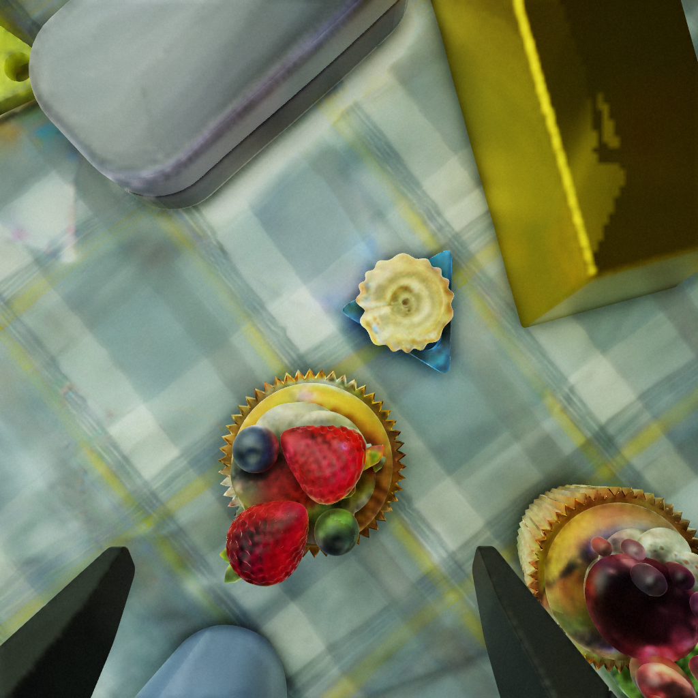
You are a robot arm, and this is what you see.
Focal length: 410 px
What's the depth of the strawberry cupcake at column 333, row 457 in this frame? [centimetres] A rough figure will do. 12 centimetres
For this image, is the camera closer to the round scalloped pastry at column 404, row 281 or not, when compared with the surface at column 540, row 634? Nope
How far off is the strawberry cupcake at column 333, row 457 from the round scalloped pastry at column 404, row 281? [centimetres] A rough figure will do. 8 centimetres
Please tell me the depth of the surface at column 78, row 278 as seen from the camera. [centimetres] A rough figure will do. 18 centimetres
